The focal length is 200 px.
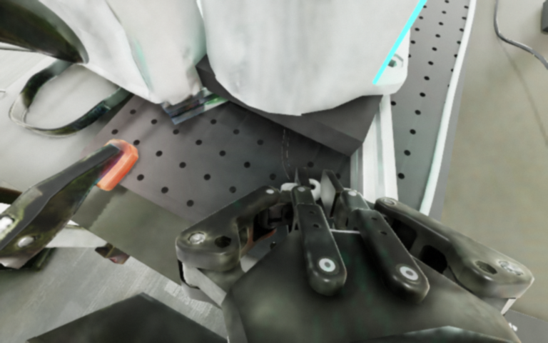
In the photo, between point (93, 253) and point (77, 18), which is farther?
point (93, 253)

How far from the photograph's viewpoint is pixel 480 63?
0.243 m

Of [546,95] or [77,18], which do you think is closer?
[77,18]

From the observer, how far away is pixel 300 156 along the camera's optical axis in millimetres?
179

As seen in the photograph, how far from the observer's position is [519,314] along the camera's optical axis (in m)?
0.135

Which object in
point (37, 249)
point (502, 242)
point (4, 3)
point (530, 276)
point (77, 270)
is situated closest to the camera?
point (530, 276)

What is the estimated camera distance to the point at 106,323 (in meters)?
0.617

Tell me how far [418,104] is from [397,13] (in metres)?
0.135

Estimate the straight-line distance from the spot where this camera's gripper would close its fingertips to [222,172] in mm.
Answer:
77

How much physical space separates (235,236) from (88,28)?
199 millimetres

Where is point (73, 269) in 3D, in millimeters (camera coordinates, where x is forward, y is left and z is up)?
(933, 952, -467)

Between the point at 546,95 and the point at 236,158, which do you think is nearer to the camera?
the point at 236,158

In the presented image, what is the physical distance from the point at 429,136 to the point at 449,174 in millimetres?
42

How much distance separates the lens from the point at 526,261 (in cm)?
16.2

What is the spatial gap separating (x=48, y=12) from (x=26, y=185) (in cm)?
14.7

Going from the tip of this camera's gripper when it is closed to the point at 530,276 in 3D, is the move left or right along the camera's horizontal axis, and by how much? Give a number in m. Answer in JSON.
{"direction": "right", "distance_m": 0.059}

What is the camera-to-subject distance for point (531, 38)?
26.1 centimetres

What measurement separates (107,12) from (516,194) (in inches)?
13.22

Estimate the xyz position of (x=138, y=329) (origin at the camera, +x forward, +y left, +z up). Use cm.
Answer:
(65.8, 45.4, -53.0)

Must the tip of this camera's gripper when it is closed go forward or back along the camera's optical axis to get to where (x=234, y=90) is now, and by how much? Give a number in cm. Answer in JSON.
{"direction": "back", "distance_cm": 1.9}

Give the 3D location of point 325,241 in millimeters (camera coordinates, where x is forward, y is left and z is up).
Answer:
(70, -18, -25)

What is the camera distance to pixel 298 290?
59mm

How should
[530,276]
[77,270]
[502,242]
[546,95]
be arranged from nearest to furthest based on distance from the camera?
[530,276], [502,242], [546,95], [77,270]

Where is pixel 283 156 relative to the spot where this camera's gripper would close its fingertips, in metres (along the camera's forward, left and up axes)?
(0.011, 0.023, 0.019)

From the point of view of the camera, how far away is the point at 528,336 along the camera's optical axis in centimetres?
13.1

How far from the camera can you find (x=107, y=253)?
0.201 metres

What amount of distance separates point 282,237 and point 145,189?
12.1 cm
